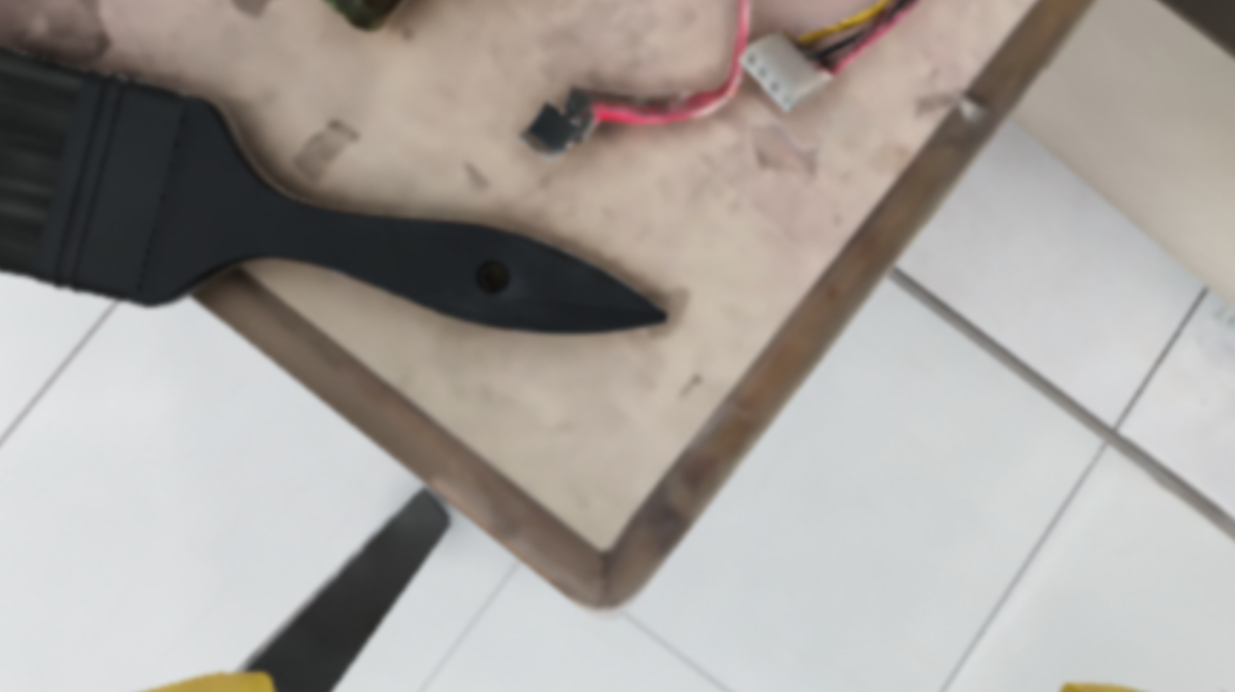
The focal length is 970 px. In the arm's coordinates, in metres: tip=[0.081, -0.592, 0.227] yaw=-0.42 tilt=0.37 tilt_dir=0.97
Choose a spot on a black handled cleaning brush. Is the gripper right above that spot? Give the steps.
Black handled cleaning brush: pixel (30, 185)
Spot straight below the gripper: (638, 409)
Offset right in the image ≈ -0.171 m
Offset up in the image ≈ 0.064 m
Image right, in the arm's axes = (cos(yaw), sin(yaw)) = (cos(-0.42), sin(-0.42)) = (0.913, -0.408)
Image up, in the arm's axes = (-sin(yaw), cos(yaw)) = (0.408, 0.913)
Move = offset right × image right + offset up × image up = -0.171 × (0.913, -0.408) + 0.064 × (0.408, 0.913) = (-0.130, 0.128) m
New position = tip + move = (0.081, -0.592) + (-0.130, 0.128) = (-0.049, -0.464) m
Length of the move = √((-0.130)² + 0.128²) = 0.182 m
Lined up (within 0.02 m)? 0.182 ≥ 0.02, so no
